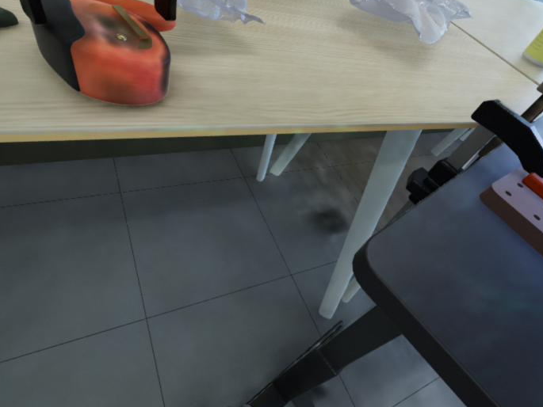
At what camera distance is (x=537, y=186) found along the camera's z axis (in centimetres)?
24.9

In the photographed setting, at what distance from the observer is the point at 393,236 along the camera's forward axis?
0.637 feet

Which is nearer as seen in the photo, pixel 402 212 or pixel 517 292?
pixel 517 292

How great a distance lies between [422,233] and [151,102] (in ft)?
0.728

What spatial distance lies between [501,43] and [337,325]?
100.6 centimetres

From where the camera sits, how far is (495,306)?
180 millimetres

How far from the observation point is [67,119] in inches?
8.64

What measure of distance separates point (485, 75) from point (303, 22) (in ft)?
1.142

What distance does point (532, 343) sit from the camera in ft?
0.555

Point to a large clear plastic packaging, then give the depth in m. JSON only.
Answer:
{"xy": [436, 11], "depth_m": 0.597}

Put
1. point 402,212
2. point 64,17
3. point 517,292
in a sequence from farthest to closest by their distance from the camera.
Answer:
point 402,212 → point 64,17 → point 517,292

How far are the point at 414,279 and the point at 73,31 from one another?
0.878ft

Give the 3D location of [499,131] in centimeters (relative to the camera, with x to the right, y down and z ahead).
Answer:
(19.9, -6.3, 26.8)

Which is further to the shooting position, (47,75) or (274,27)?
(274,27)

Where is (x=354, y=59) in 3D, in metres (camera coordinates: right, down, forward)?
(0.115, -0.197, 0.431)

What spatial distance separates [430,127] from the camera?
1.236 feet

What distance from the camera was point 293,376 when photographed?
0.856m

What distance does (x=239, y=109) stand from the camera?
282 mm
